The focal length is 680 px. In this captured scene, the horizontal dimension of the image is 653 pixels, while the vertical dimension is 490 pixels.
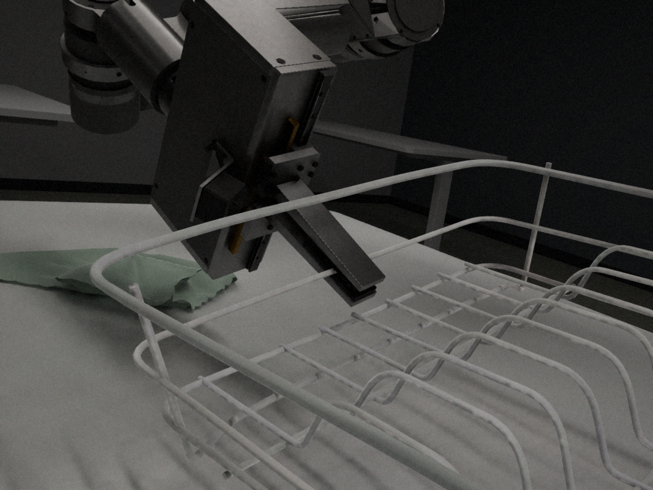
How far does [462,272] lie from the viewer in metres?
0.465

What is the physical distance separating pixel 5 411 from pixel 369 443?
0.884 ft

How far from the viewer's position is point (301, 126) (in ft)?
1.306

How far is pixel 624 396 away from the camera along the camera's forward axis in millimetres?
510

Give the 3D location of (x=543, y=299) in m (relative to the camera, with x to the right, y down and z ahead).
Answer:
(0.107, 0.027, 0.338)

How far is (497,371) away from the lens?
52.3 centimetres

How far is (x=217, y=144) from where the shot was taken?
0.411 m

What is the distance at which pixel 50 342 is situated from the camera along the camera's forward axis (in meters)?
0.460

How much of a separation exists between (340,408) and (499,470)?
163 millimetres

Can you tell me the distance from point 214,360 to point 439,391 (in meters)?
0.246

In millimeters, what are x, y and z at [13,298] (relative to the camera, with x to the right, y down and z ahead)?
(-244, 42, 532)

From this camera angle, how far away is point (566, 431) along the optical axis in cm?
43.8

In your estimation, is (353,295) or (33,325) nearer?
(353,295)

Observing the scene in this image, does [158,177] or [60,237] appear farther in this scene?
[60,237]

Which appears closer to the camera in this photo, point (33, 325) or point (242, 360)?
point (242, 360)

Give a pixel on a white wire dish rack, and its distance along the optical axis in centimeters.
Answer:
(334, 411), 18.0 centimeters

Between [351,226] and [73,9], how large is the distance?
0.599 meters

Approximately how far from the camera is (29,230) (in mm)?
738
